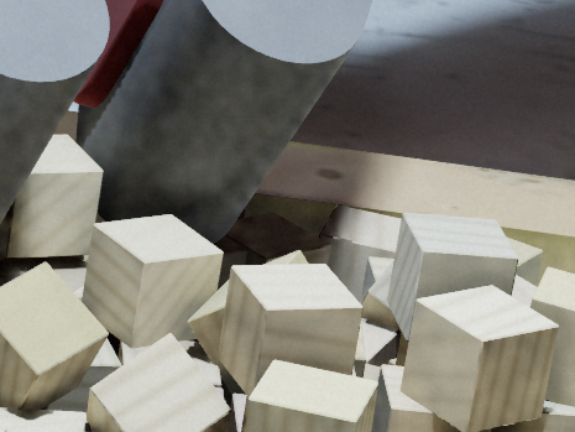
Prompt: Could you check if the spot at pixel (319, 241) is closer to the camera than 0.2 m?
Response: No.

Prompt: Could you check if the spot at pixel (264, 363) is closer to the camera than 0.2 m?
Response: No.

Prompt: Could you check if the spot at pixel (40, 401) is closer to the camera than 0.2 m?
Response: No.

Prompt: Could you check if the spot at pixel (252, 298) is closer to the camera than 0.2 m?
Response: No.

